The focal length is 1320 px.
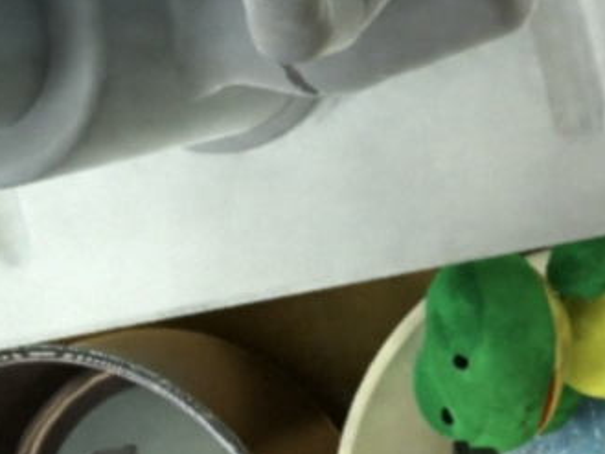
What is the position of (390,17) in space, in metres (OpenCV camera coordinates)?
(0.010, -0.024, 0.153)

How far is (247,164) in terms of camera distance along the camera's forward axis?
8.99 inches

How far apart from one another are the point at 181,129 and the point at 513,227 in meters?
0.06

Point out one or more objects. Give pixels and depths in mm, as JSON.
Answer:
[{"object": "green toy", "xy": [477, 385], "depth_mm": 236}]

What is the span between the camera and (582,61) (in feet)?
0.68

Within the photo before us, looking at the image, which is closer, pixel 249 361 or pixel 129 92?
pixel 129 92

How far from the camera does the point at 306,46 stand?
0.11m

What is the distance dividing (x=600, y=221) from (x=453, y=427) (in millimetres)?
59

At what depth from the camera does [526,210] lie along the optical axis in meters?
0.21

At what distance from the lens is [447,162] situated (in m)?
0.21

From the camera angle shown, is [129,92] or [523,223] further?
[523,223]

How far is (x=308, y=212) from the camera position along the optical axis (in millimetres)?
226

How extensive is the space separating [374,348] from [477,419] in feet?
0.29

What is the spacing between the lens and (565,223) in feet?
0.69

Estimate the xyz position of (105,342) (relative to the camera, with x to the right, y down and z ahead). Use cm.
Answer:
(-4.7, 2.7, 31.4)

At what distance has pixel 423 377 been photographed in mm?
252

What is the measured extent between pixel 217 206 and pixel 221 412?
72 millimetres

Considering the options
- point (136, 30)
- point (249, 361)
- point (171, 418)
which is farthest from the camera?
point (171, 418)
